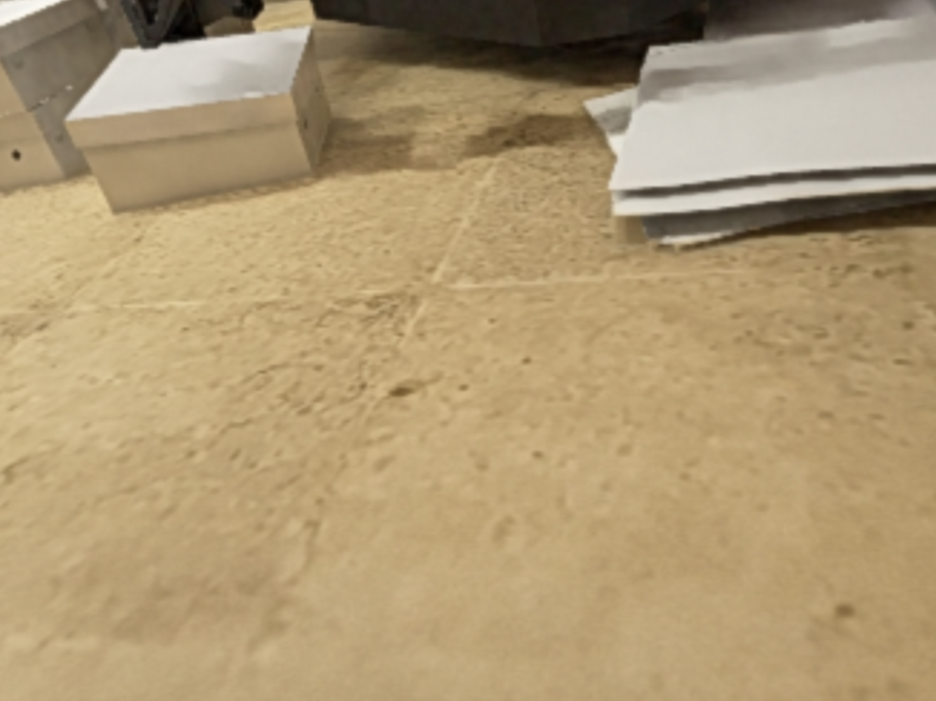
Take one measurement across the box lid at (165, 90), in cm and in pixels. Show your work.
Real size ≈ 21.1 cm
Edges: (80, 101), (312, 72)
Apparent size = √((312 − 80)² + (101 − 72)²) = 234 px
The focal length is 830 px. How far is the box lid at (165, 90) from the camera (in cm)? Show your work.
Distance = focal length × real size ÷ apparent size = 830 × 21.1 ÷ 234 = 74.8 cm
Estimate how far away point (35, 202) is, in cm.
85.8
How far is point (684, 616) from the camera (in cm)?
31.5
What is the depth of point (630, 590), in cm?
32.9
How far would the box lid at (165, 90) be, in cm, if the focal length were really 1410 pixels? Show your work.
Distance = focal length × real size ÷ apparent size = 1410 × 21.1 ÷ 234 = 127.1 cm
